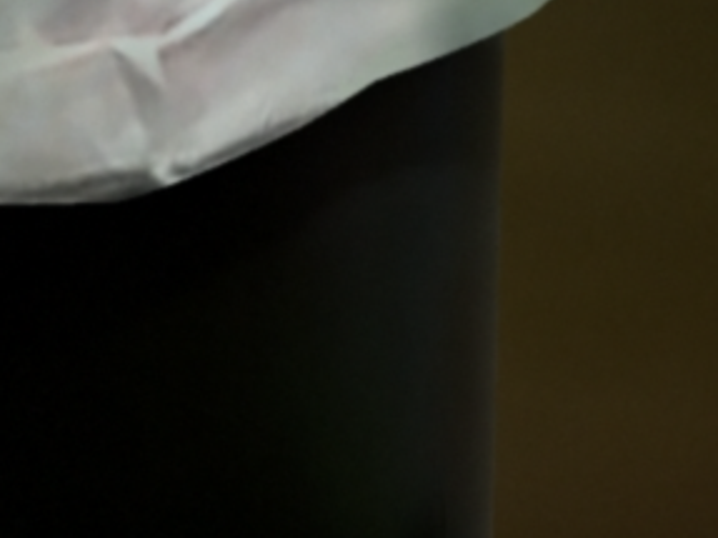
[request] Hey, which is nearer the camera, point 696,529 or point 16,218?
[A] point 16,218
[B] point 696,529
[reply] A
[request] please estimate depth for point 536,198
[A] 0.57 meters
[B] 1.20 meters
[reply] B
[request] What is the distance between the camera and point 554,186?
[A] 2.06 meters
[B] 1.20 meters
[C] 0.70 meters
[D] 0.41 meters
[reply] B
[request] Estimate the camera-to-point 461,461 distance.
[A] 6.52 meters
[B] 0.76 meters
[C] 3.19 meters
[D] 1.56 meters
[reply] B
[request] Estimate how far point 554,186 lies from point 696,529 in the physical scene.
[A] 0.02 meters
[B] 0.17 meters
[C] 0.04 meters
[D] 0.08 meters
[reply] B
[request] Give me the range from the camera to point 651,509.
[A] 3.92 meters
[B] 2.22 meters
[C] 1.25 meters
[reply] C
